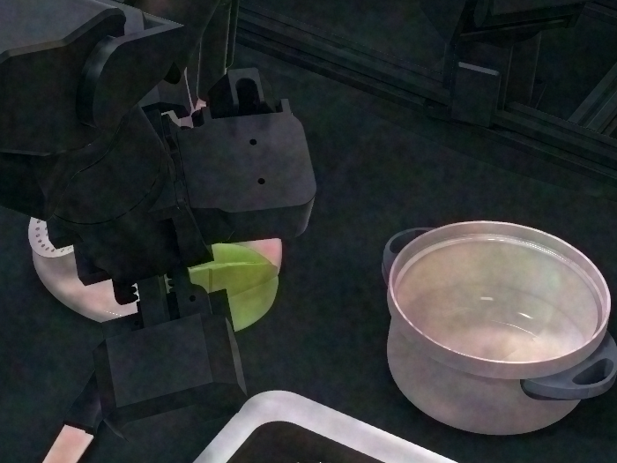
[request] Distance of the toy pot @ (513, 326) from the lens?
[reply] 116.3 centimetres
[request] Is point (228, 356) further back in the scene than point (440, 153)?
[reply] No
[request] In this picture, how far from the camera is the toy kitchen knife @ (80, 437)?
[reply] 106.6 centimetres
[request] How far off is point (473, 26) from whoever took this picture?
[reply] 127.5 centimetres
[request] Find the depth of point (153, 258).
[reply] 94.1 centimetres
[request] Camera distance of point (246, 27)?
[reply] 136.1 centimetres
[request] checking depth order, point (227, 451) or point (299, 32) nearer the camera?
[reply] Point (227, 451)
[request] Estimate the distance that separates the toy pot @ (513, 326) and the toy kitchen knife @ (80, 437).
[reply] 25.0 centimetres
